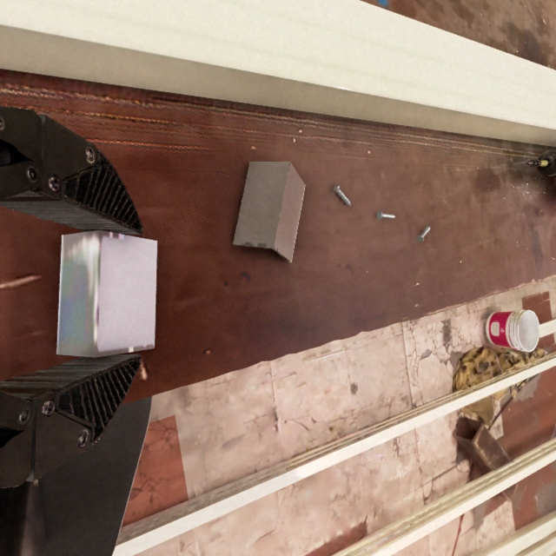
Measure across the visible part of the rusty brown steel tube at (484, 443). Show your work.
Physical size ≈ 12.7 cm
Edge pixels: (470, 454), (493, 436)
Size in the image = √((493 − 470)² + (454 − 436)²) = 29 px
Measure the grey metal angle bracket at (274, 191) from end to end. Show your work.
Physical size ≈ 5.8 cm
Edge pixels: (263, 247), (280, 161)
Size in the image = √((280 − 263)² + (247 − 161)²) = 88 px
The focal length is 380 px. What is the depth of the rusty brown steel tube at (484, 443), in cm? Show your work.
Depth = focal length × physical size / size in the image = 380 × 12.7 / 29 = 166.4 cm
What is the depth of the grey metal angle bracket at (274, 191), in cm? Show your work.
Depth = focal length × physical size / size in the image = 380 × 5.8 / 88 = 25.0 cm
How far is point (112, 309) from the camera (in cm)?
17.7
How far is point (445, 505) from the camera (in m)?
1.399
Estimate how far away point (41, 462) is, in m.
0.114
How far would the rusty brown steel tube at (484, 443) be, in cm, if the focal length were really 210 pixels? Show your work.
Depth = focal length × physical size / size in the image = 210 × 12.7 / 29 = 92.0 cm
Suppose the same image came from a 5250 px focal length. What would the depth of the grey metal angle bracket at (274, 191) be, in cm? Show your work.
Depth = focal length × physical size / size in the image = 5250 × 5.8 / 88 = 346.0 cm
